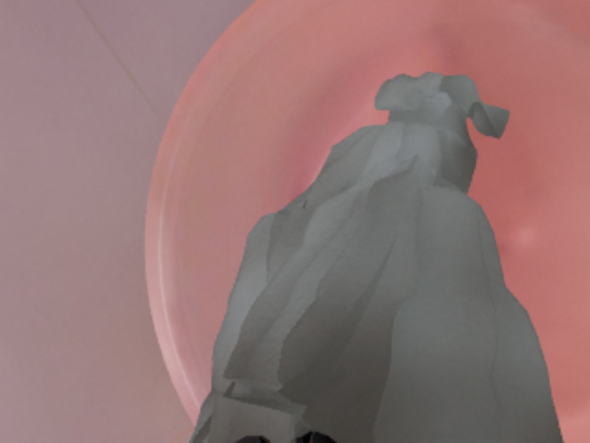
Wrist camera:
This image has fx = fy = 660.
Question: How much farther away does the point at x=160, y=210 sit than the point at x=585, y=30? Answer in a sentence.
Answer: That's about 54 millimeters.

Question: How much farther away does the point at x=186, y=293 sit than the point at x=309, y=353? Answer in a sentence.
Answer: That's about 163 millimeters.

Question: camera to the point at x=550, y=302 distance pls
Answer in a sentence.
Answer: It's about 300 millimeters away.

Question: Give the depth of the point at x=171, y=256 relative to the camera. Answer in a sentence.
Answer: It's roughly 310 millimeters from the lens.

